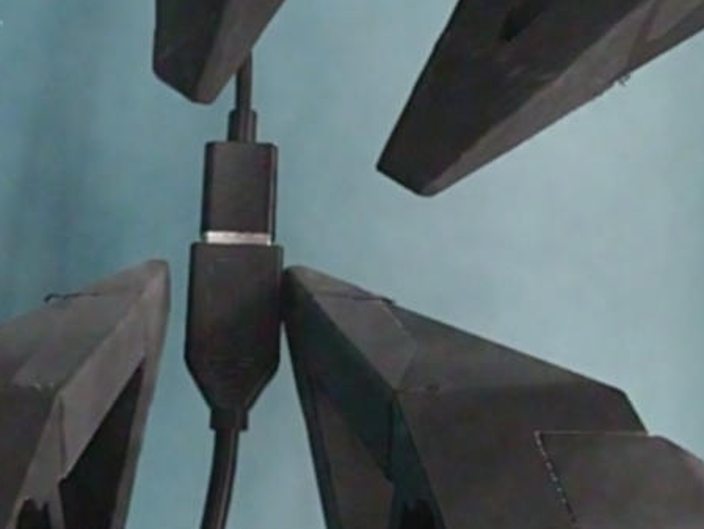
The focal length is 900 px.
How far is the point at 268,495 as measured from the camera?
7.78 inches

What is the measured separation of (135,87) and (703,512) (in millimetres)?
164

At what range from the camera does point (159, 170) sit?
0.21m

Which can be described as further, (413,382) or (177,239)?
(177,239)

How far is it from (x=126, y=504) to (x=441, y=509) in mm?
67

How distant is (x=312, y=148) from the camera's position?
0.747 feet

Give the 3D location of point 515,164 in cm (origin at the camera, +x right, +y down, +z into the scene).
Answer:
(4.2, -2.6, 25.4)

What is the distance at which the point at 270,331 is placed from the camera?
0.16 metres

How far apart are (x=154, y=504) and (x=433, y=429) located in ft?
0.37

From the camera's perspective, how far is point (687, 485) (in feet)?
0.28

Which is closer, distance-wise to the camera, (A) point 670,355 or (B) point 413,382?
(B) point 413,382

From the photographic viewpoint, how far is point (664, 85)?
0.938 feet

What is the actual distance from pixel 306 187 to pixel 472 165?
0.262 ft

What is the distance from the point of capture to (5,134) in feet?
0.63

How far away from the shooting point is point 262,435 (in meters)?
0.20

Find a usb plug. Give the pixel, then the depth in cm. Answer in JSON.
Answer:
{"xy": [235, 168], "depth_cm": 16.5}

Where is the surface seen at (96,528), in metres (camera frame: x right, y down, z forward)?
(-0.035, 0.037, 0.120)
